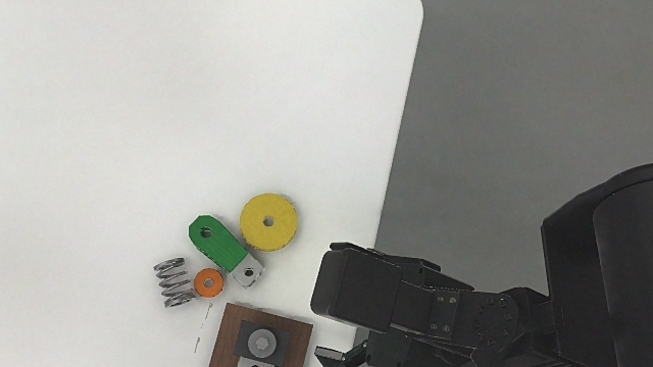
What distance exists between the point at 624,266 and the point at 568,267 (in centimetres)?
6.0

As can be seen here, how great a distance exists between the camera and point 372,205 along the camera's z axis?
75.8cm

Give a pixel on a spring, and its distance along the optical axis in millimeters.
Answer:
(168, 304), 692 millimeters

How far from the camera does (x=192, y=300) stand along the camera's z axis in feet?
2.343

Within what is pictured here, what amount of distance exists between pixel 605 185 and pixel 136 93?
1.597 ft

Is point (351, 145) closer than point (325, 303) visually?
No

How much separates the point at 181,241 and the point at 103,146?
0.123 meters

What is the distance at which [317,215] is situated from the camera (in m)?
0.751

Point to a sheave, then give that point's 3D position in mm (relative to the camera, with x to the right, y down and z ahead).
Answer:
(260, 212), at (-64, 28, 732)

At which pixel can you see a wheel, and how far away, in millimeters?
[201,280], 716 millimeters

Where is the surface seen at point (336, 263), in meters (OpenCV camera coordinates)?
(0.006, 0.049, 0.465)

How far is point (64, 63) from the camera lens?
0.765 m

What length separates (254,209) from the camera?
2.401 ft

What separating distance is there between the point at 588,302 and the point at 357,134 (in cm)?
35.1

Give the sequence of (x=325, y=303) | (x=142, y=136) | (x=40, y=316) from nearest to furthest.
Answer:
1. (x=325, y=303)
2. (x=40, y=316)
3. (x=142, y=136)

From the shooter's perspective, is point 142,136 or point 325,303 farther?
point 142,136

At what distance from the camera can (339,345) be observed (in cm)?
72.3

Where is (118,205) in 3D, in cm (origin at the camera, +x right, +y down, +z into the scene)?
(-20.2, 2.1, 73.5)

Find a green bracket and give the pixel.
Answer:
[224,258]

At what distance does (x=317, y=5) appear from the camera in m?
0.805

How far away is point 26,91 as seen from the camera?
754 mm
